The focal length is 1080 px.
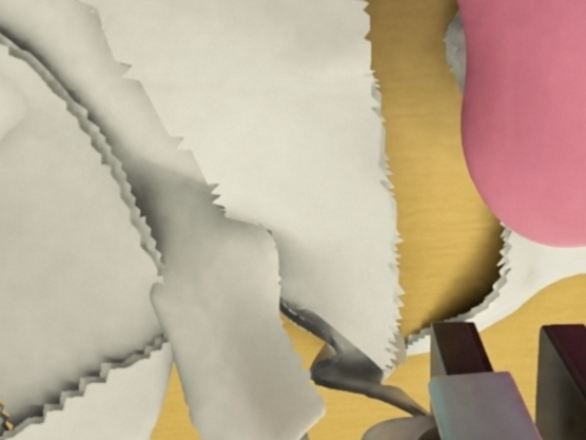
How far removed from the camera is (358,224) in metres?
0.36

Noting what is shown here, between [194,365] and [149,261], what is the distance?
3.7 cm

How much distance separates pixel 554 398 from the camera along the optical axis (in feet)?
0.52

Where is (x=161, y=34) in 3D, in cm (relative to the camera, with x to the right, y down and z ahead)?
(-3.6, -5.2, 30.0)

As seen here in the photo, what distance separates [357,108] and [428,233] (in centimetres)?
10.6

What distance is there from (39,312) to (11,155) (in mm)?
53

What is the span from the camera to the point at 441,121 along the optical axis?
37.8 centimetres

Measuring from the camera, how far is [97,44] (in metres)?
0.33

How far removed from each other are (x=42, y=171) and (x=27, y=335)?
5.5 centimetres

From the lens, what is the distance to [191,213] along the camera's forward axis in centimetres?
37.7

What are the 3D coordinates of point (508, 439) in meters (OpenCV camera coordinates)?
(0.022, 0.022, 0.108)

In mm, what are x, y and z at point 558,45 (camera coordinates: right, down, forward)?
(59, -38, 235)

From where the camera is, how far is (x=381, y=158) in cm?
34.3

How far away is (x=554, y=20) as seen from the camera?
232 mm

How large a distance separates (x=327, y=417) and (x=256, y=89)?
0.798ft

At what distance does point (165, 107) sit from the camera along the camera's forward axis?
320mm

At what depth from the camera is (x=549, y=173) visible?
0.875ft

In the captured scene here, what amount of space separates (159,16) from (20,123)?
84mm
